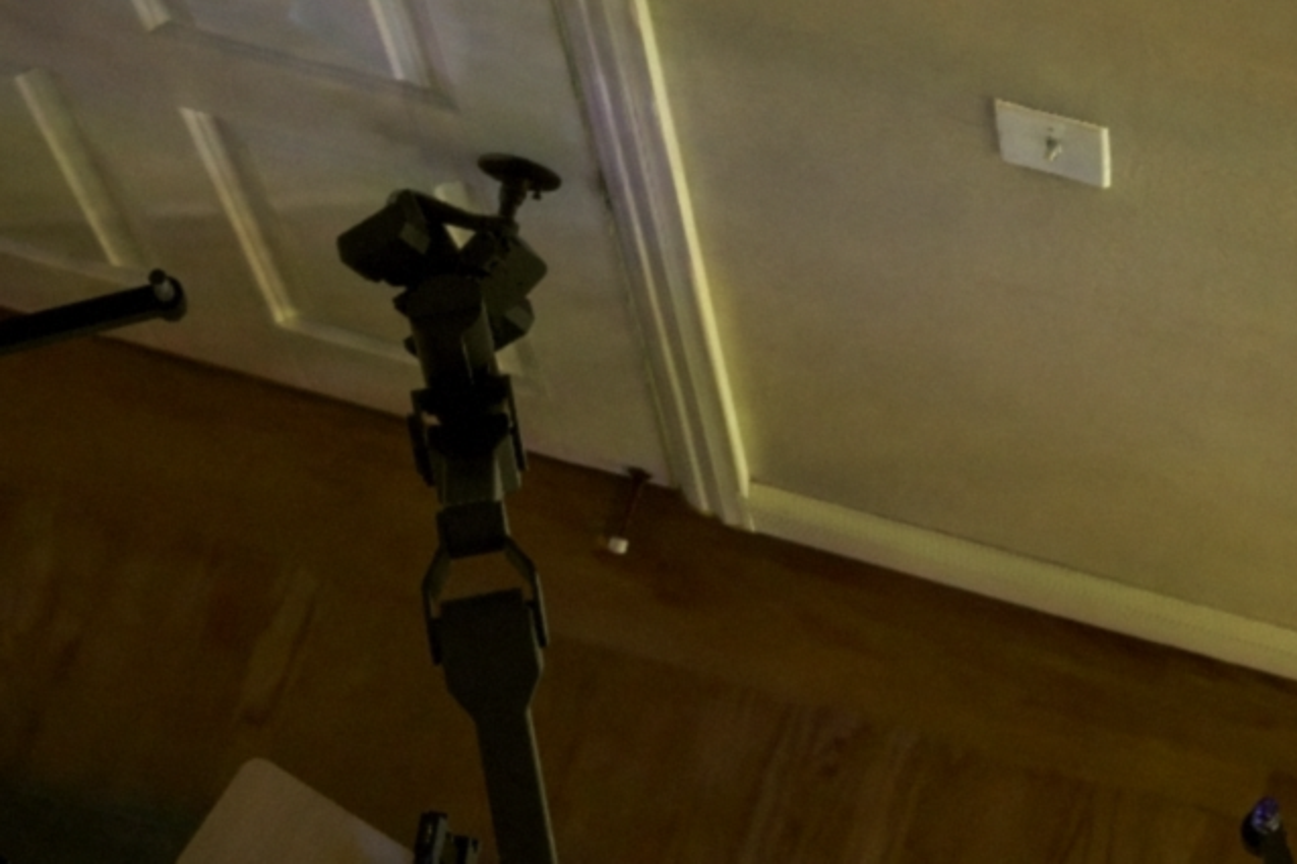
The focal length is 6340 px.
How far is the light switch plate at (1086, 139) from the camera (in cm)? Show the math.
True size ~ 8.1 cm
Edge pixels: (998, 129), (1109, 158)
Size in pixels = sqrt((1109 - 998)**2 + (158 - 129)**2) = 115 px
Depth = focal length * true size / size in pixels = 6340 * 8.1 / 115 = 446.6 cm
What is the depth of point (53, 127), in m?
5.165
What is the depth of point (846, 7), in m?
4.301
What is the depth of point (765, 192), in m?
4.766
